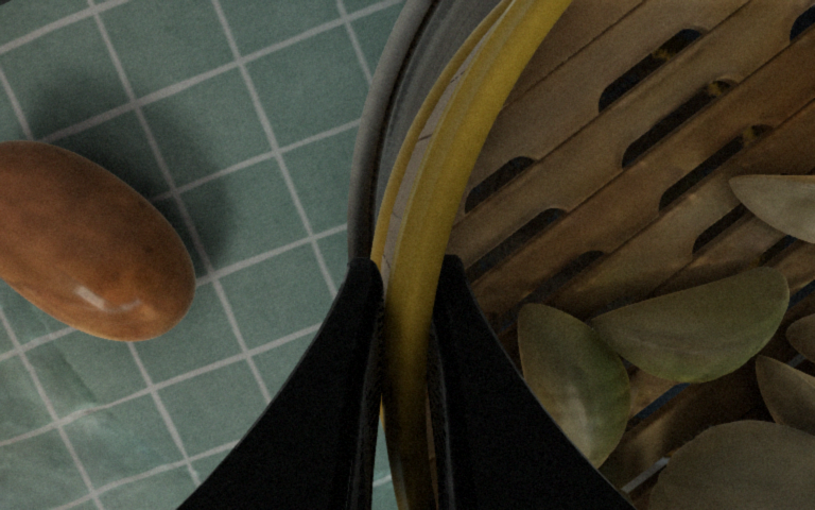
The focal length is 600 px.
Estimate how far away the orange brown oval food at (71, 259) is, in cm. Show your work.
Physical size ≈ 5.5 cm
Edge pixels: (39, 309), (124, 181)
Size in pixels = √((124 - 39)² + (309 - 181)²) = 154 px
Depth = focal length · physical size / size in pixels = 600 · 5.5 / 154 = 21.4 cm
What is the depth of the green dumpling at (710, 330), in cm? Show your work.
Physical size ≈ 3.7 cm
Edge pixels: (622, 356), (787, 308)
Size in pixels = √((787 - 622)² + (356 - 308)²) = 172 px
Depth = focal length · physical size / size in pixels = 600 · 3.7 / 172 = 12.9 cm
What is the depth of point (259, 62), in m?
0.25
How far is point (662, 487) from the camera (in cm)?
13.3
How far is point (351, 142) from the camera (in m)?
0.26
